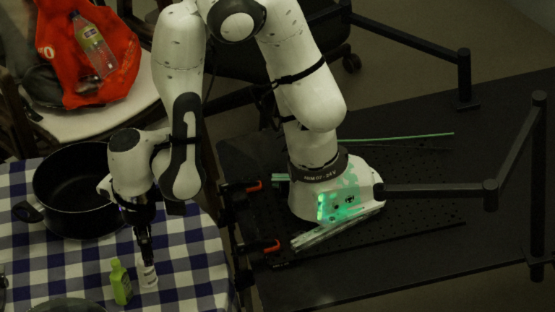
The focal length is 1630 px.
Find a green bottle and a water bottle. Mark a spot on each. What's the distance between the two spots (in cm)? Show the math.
Green bottle: pixel (118, 279), depth ≈ 360.1 cm
Water bottle: pixel (84, 37), depth ≈ 447.2 cm
Gap in the image plane ≈ 62.4 cm
Depth gap = 447.2 − 360.1 = 87.1 cm
Distance = √(gap in the image plane² + depth gap²) = √(62.4² + 87.1²) = 107.1 cm
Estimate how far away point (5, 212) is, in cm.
391.6
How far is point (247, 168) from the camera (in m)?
3.884
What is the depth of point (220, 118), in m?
5.233
